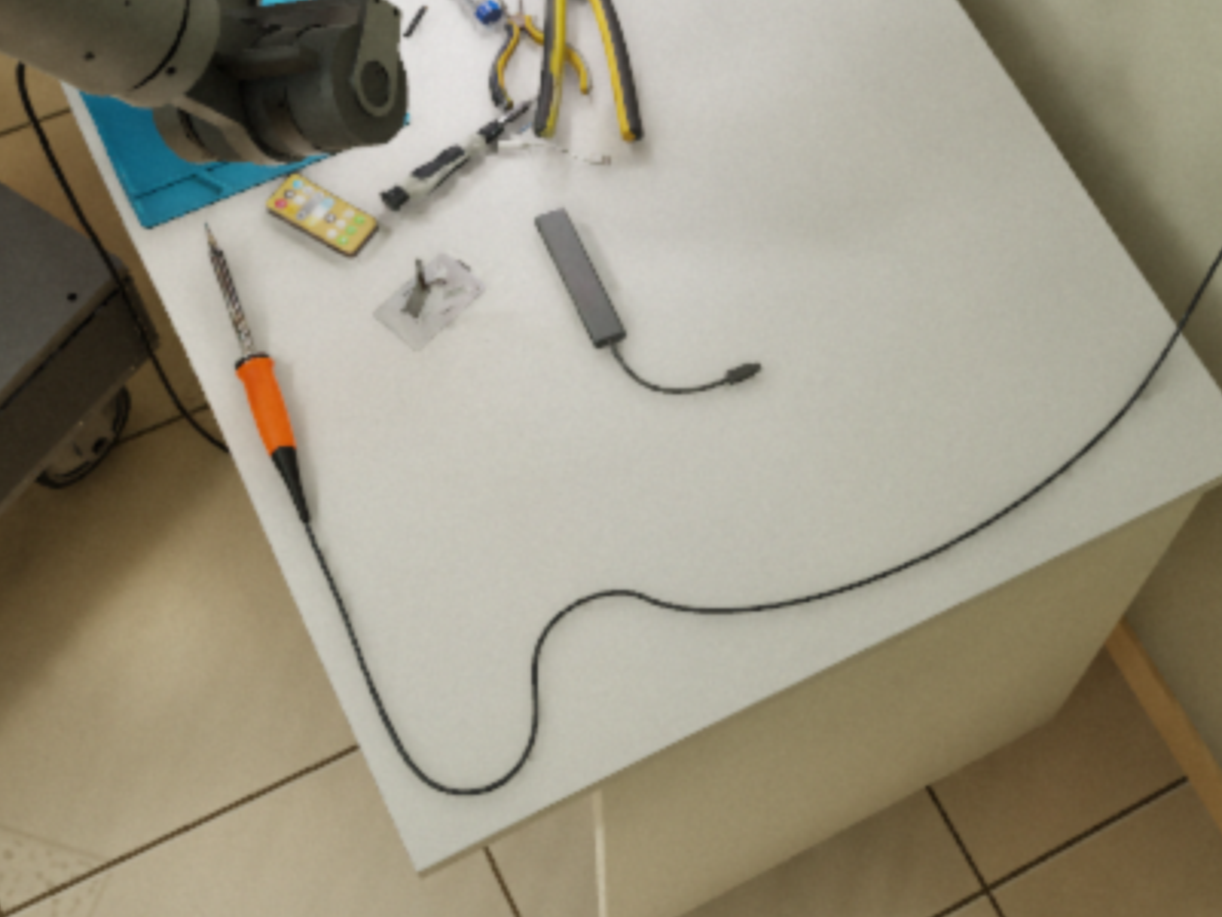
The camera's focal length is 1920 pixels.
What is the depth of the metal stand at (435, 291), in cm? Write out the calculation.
Actual size ≈ 8.2 cm
Edge pixels: (398, 336), (461, 260)
Apparent size = √((461 - 398)² + (336 - 260)²) = 99 px
Depth = focal length × actual size / apparent size = 1920 × 8.2 / 99 = 159.0 cm
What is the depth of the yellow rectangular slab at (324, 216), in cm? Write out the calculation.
Actual size ≈ 8.8 cm
Edge pixels: (276, 189), (367, 241)
Apparent size = √((367 - 276)² + (241 - 189)²) = 105 px
Depth = focal length × actual size / apparent size = 1920 × 8.8 / 105 = 160.9 cm
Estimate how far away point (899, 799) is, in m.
2.168
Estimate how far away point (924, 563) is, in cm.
147.8
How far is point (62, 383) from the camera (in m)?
1.932
